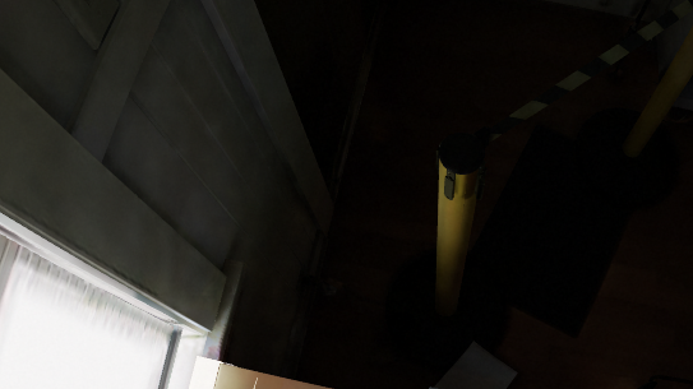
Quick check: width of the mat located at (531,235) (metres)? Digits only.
0.39
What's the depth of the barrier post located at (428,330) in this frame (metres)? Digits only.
1.74
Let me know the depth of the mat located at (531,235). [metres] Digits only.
1.83
